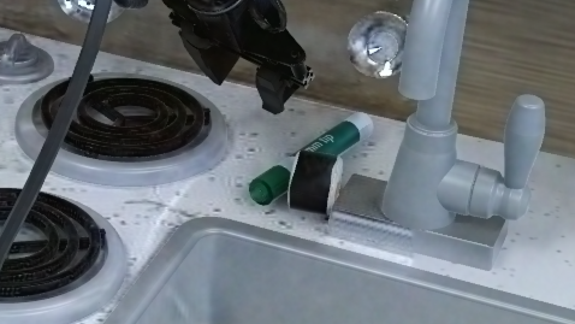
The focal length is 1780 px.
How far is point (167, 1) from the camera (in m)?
1.059
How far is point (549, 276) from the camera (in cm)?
101.9
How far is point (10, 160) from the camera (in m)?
1.086
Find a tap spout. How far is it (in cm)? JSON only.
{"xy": [445, 22], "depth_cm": 90.4}
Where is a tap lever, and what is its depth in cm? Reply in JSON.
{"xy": [531, 133], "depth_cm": 98.1}
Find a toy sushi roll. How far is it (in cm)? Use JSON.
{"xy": [314, 175], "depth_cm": 103.6}
